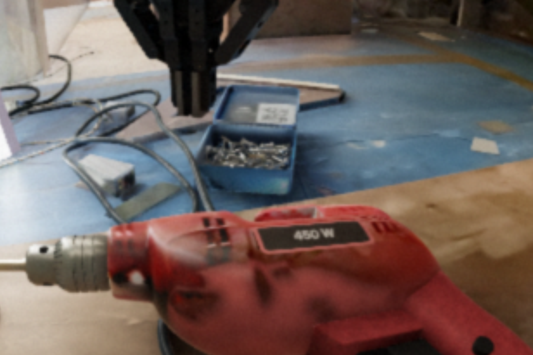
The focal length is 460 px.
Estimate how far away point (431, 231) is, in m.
0.315
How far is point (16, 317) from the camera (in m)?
0.241
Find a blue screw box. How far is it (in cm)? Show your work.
Pixel: (260, 109)
Edges: (204, 135), (295, 141)
Size in the image = √((295 - 204)² + (141 - 135)²) = 91 px
Real size ≈ 9.8 cm
Distance = focal length · real size / size in the image = 460 · 9.8 / 91 = 49.5 cm
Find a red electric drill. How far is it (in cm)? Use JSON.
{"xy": [372, 272], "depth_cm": 19.7}
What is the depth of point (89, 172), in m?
0.424
